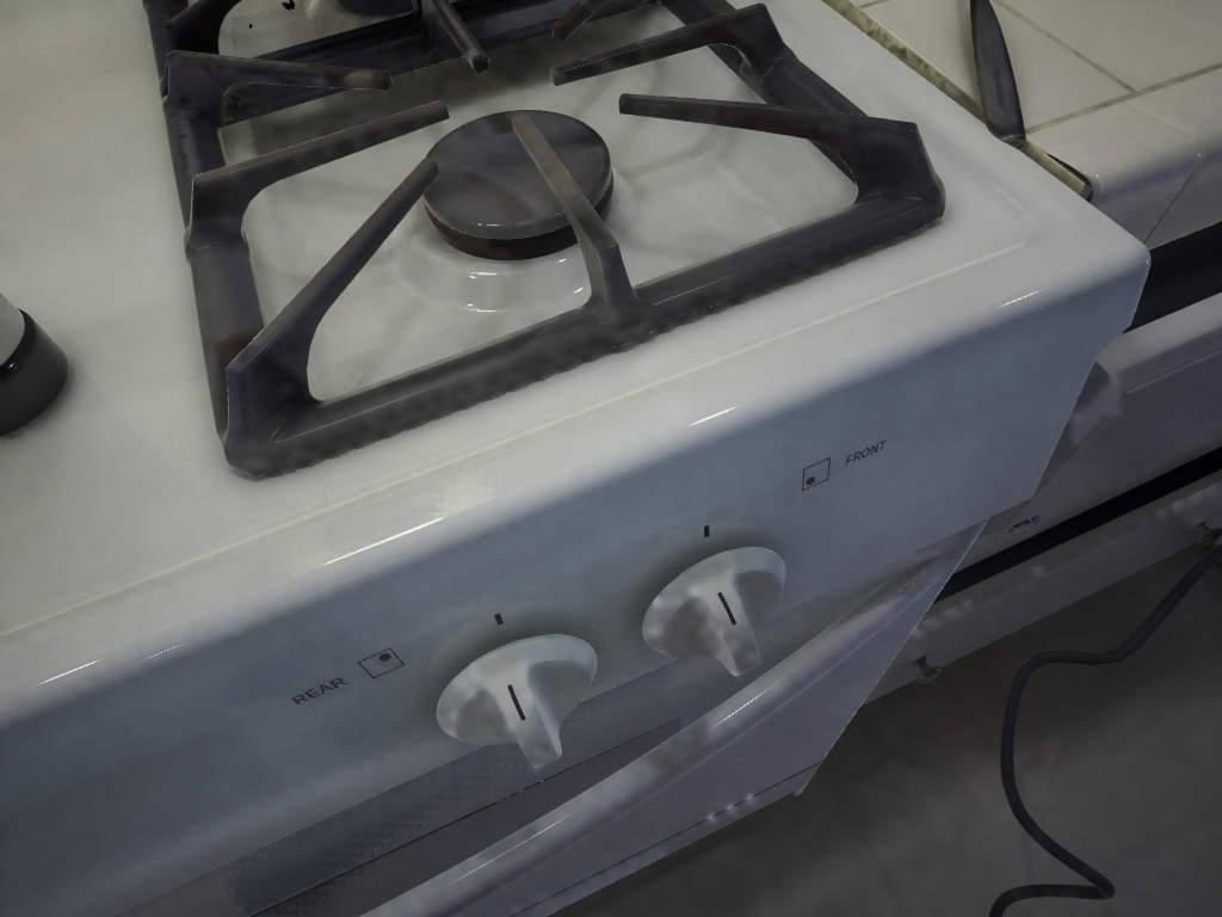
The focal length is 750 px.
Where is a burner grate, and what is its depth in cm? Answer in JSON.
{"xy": [289, 428], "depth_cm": 22.8}
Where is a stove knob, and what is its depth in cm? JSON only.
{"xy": [685, 613], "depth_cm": 25.6}
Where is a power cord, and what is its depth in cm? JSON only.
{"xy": [1108, 887], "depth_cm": 45.5}
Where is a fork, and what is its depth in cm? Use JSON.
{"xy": [1007, 115], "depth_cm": 29.7}
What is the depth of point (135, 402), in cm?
25.0
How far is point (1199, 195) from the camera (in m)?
0.304
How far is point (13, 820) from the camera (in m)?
0.210
